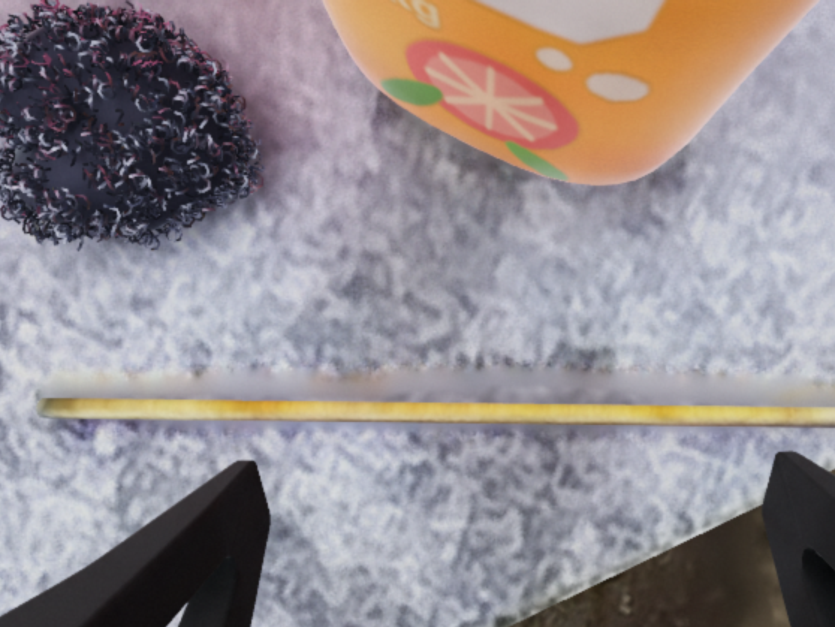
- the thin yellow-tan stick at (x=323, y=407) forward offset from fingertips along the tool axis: 7 cm
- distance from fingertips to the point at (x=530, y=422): 8 cm
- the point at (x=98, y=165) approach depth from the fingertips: 8 cm
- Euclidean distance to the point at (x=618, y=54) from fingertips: 7 cm
